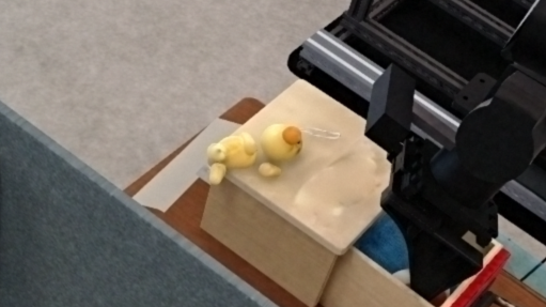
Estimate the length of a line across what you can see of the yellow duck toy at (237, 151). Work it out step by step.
True span ≈ 4.2 cm
Endpoints: (211, 166), (254, 142)
Span in the image = sqrt((254 - 211)^2 + (166 - 142)^2) = 49 px
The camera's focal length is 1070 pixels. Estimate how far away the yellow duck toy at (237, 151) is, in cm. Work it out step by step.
Depth = focal length * true span / span in the image = 1070 * 4.2 / 49 = 91.7 cm
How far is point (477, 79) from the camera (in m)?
1.191
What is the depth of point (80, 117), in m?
1.988
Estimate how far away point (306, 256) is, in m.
0.948
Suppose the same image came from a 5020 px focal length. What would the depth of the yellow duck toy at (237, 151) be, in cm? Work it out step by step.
Depth = focal length * true span / span in the image = 5020 * 4.2 / 49 = 430.3 cm
